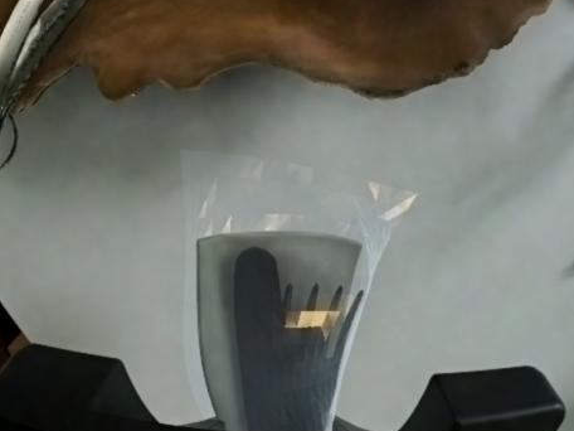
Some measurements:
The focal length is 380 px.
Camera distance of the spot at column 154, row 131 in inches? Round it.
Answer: 6
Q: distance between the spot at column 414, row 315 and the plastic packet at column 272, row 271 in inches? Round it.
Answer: 5
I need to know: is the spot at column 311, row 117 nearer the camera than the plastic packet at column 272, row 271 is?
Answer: no
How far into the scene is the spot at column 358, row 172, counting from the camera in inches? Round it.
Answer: 7
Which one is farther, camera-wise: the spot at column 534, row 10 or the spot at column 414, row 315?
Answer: spot at column 414, row 315
